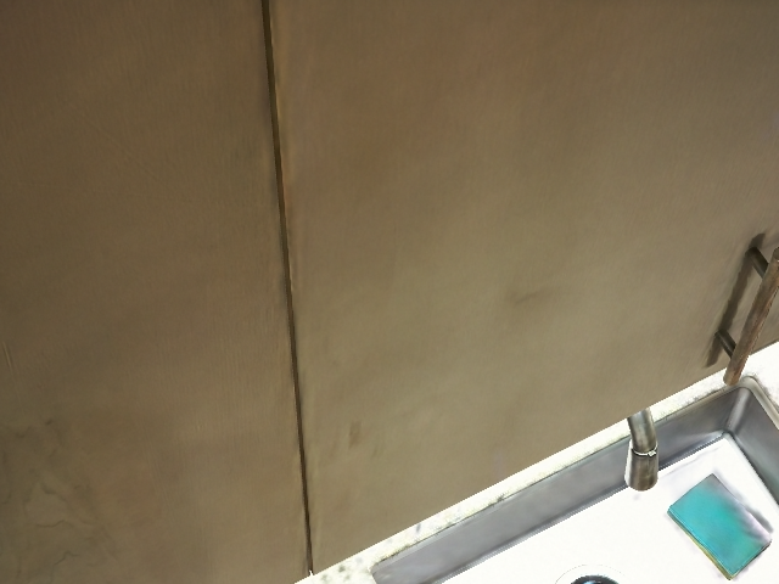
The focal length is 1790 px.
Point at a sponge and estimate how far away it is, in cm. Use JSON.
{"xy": [716, 526], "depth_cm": 216.4}
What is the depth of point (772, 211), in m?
1.242
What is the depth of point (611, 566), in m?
2.158
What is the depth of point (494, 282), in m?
1.109
